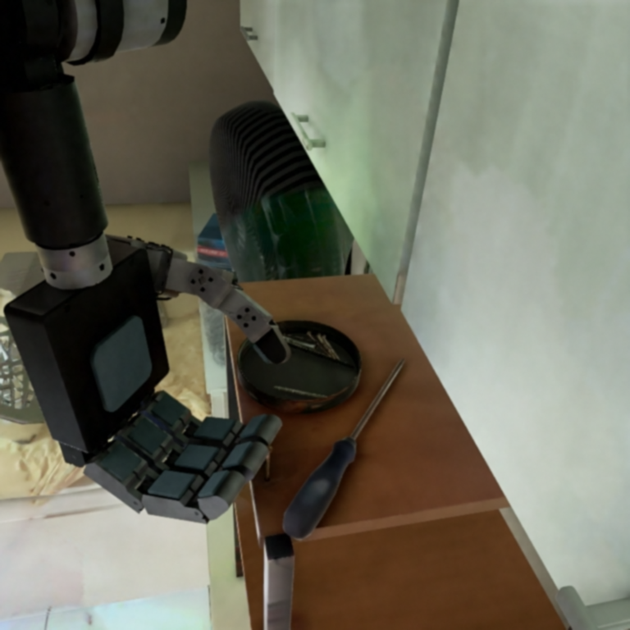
Operator: Q: distance between the round black container at 308,371 and the blue handled screwdriver at 298,528, in centimetres? Just the number.
Robot: 18.4
Operator: What's the distance from my viewpoint to the round black container at 308,371, in centimetres? Just the number.
Robot: 54.5
Operator: If I'm looking through this camera, how far away is the blue handled screwdriver at 298,528, in centimetres? Just the number.
Robot: 38.7
Operator: Camera-wise, the spot at 40,603 or the spot at 387,313, which is closer?
Robot: spot at 387,313
Operator: the camera and the spot at 326,293 less than 150cm apart?
Robot: Yes
